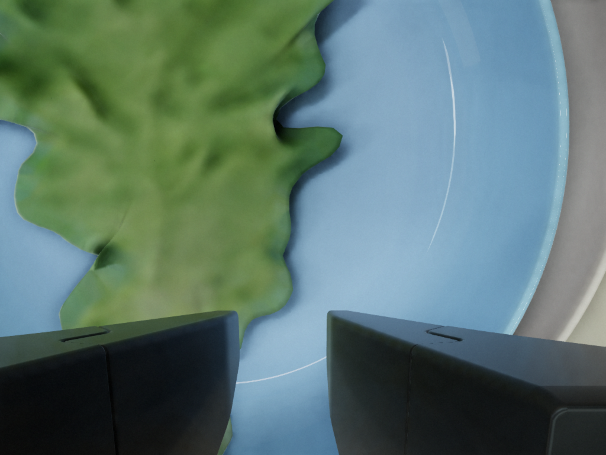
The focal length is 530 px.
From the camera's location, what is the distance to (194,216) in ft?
0.506

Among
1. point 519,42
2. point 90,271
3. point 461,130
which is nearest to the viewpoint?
point 519,42

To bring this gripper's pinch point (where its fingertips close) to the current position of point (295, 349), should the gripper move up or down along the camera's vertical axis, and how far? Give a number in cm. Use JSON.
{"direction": "down", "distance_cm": 2.0}

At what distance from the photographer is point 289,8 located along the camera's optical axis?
13.9 centimetres

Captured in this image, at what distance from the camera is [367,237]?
0.517 feet

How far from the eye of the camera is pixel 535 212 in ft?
0.405

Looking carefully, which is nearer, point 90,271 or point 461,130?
point 461,130

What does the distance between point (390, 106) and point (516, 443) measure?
0.427ft

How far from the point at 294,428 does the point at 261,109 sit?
94 mm

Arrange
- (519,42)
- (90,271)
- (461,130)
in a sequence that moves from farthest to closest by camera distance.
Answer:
(90,271)
(461,130)
(519,42)

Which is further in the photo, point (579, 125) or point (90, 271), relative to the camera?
point (90, 271)

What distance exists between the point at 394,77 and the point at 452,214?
4.2 centimetres

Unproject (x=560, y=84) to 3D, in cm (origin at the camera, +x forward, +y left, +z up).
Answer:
(11.3, -5.5, 3.1)

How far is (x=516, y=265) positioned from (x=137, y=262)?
0.108 meters

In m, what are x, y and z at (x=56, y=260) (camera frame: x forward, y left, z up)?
(0.177, 0.083, -0.011)

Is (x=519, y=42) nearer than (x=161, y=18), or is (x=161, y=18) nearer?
(x=519, y=42)

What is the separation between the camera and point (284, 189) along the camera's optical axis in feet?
0.500

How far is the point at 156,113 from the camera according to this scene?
0.150 m

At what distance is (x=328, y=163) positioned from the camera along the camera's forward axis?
155mm

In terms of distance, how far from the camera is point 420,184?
152 mm

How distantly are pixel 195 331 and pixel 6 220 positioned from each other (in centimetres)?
13.9

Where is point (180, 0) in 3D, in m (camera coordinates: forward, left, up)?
(0.144, 0.034, 0.062)

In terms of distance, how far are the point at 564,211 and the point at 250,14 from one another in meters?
0.100

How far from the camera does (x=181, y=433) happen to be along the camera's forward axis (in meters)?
0.064

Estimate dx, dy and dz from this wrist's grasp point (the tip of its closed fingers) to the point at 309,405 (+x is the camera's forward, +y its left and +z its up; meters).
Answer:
(0.062, -0.006, -0.035)

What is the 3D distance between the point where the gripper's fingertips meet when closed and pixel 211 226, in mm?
63

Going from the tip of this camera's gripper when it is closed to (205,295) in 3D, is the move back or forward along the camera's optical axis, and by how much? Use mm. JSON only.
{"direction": "forward", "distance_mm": 61}
